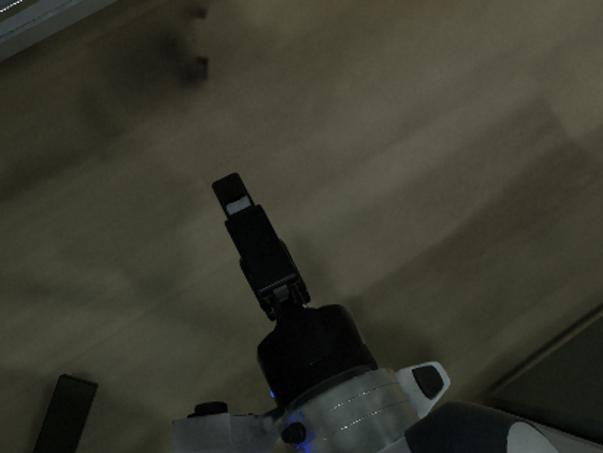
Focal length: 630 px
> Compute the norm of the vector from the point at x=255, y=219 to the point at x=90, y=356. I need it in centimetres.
Roughly 95.7 cm in a straight line.
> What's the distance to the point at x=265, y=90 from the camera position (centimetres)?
The camera is 136.4 cm from the point at x=265, y=90.
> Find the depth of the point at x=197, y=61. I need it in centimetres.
Roughly 135.5 cm from the viewpoint.
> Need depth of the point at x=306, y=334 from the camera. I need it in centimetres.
I'd say 41.1 cm.
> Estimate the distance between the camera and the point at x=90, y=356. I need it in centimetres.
Close to 124.3 cm.
